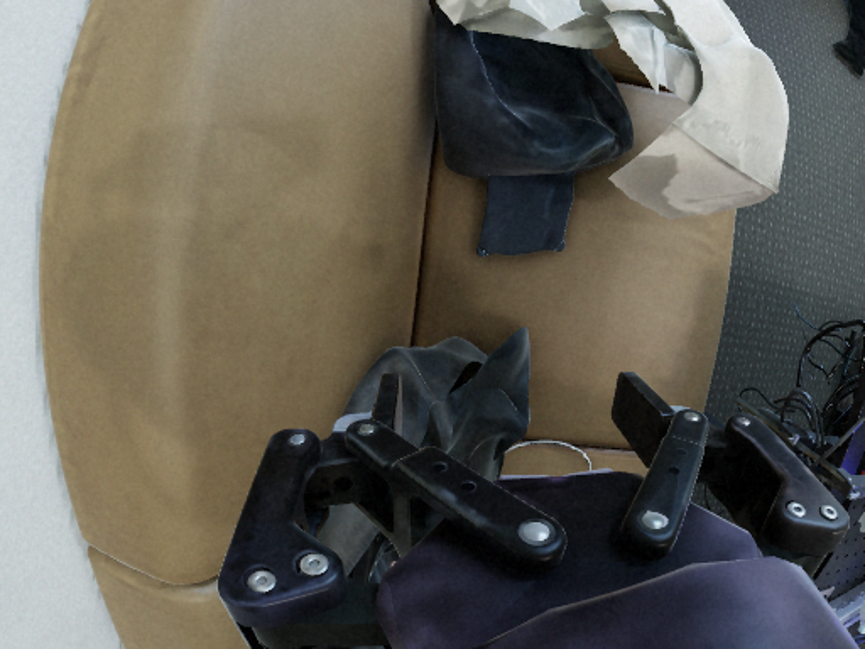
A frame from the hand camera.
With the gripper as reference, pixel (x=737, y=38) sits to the right.
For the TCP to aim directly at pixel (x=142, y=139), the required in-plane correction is 20.3 centimetres to the left and 11.9 centimetres up.
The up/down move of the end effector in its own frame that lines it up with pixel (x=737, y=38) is 26.1 centimetres up.
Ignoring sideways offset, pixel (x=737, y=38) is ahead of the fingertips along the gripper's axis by 20.1 centimetres.
